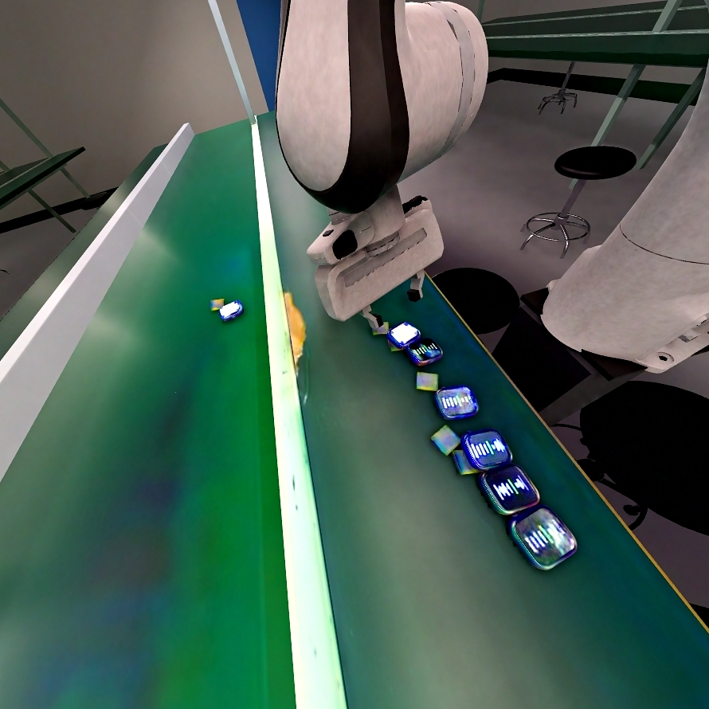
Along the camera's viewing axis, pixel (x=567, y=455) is 30 cm out.
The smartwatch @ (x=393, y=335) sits 40 cm from the camera.
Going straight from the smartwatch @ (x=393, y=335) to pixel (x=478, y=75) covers 28 cm.
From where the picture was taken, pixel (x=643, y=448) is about 52 cm away.
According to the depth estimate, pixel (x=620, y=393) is 59 cm from the camera.
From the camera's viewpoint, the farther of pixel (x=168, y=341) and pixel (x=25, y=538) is pixel (x=168, y=341).
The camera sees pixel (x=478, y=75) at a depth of 18 cm.
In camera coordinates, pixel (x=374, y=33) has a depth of 11 cm.
